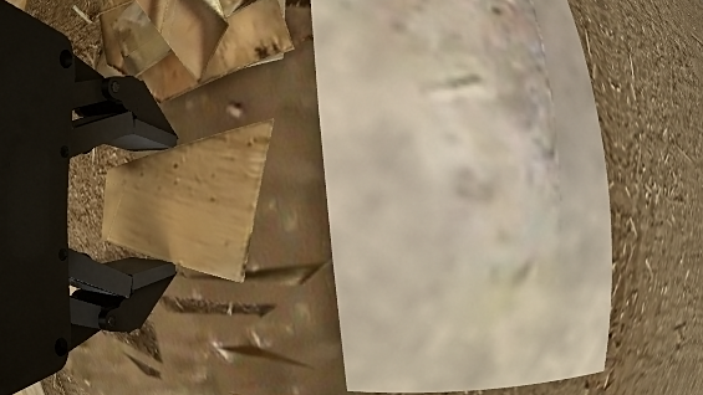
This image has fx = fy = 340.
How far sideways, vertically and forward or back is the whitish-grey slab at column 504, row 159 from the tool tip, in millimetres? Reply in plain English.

Expressed in the hand's own frame, the displacement to the whitish-grey slab at column 504, row 159 is 178 millimetres right, 24 millimetres up and 21 millimetres forward.

